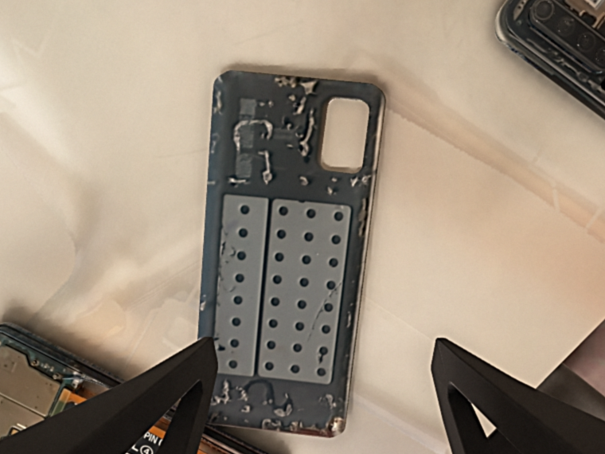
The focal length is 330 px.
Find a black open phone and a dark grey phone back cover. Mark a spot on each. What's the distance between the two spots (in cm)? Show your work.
Black open phone: at (601, 1), depth ≈ 12.4 cm
Dark grey phone back cover: at (286, 361), depth ≈ 15.2 cm
Difference across the image ≈ 18.9 cm
Depth difference = 15.2 - 12.4 = 2.8 cm
Straight-line distance = sqrt(difference across the image^2 + depth difference^2) = sqrt(18.9^2 + 2.8^2) = 19.1 cm
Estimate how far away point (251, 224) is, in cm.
14.5
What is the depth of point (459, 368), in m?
0.090
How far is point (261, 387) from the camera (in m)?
0.154
